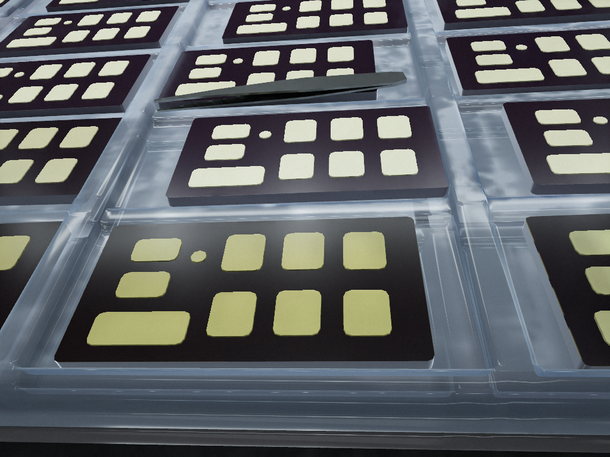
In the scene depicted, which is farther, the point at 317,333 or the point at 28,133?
the point at 28,133

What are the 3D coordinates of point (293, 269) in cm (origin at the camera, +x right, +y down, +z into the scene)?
(-0.3, 1.2, 15.3)

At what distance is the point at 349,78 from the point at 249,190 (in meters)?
0.08

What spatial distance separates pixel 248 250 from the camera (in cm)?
16.0

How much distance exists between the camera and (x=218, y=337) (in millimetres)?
138

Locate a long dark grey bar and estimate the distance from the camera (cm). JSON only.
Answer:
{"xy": [289, 88], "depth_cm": 22.3}

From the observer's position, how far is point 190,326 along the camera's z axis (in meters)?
0.14

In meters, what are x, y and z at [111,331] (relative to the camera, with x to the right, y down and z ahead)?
(-0.055, 0.029, 0.142)

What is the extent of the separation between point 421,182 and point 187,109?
0.369ft

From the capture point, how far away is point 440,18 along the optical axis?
282 millimetres

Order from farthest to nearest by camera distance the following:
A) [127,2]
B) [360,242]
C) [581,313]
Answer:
[127,2] → [360,242] → [581,313]

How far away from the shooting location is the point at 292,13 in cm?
29.8

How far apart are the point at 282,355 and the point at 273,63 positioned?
0.17 meters

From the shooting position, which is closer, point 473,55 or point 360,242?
point 360,242

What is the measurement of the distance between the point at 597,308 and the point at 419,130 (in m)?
0.10

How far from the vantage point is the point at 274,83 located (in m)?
0.23

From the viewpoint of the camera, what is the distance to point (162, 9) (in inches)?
12.65

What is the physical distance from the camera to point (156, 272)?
0.515 feet
